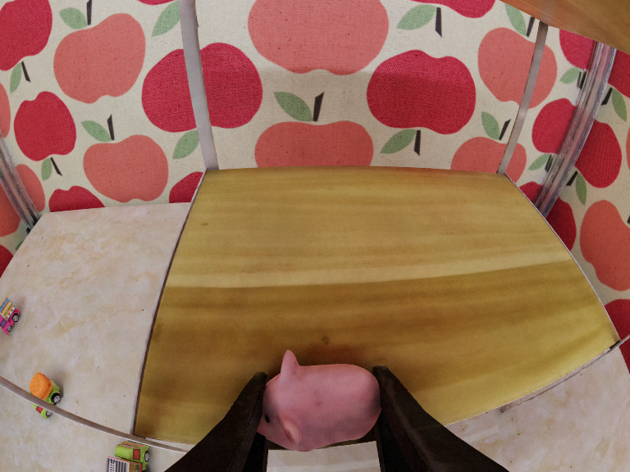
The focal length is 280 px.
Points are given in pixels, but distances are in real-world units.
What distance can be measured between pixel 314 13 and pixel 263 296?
0.355 m

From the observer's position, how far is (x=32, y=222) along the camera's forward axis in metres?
0.412

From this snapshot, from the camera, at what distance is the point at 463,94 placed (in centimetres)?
36.4

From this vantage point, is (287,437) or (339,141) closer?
(287,437)

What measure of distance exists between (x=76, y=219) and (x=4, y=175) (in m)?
0.230

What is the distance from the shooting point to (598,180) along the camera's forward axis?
1.118ft

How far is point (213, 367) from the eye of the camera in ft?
0.347

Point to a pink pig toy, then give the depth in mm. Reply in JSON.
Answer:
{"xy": [295, 392], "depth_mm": 80}

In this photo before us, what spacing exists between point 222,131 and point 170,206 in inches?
6.34

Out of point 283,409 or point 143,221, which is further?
point 143,221

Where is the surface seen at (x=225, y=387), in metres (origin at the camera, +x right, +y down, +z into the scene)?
(-0.037, 0.063, 0.100)

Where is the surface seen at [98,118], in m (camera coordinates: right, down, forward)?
(-0.355, -0.193, 0.334)

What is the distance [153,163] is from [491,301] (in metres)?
0.488

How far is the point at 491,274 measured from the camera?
0.478ft

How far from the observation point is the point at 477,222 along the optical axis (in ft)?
0.594

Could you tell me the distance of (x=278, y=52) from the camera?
0.318 metres

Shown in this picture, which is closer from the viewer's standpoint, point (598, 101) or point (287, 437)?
point (287, 437)

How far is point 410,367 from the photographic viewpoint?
10.8 centimetres
